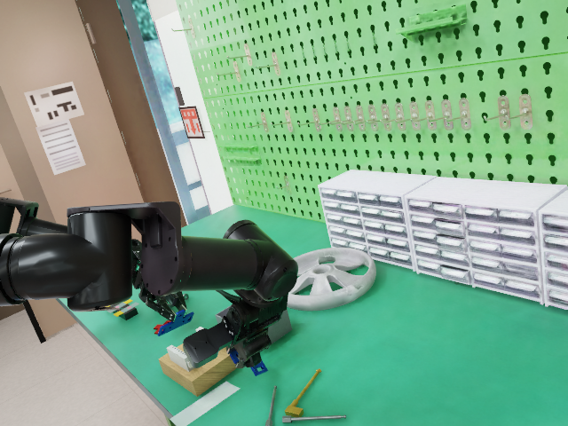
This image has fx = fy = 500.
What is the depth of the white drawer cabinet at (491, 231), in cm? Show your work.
True size ≈ 32.7 cm
Endpoints: (407, 214), (540, 242)
Size in the image = √((540 − 407)² + (242 − 214)²) = 136 px
Distance from the camera = focal length × true size ÷ size in the image = 500 × 32.7 ÷ 136 = 120.2 cm
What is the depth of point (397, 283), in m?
1.300
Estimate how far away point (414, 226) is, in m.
1.271
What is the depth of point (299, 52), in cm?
159.3
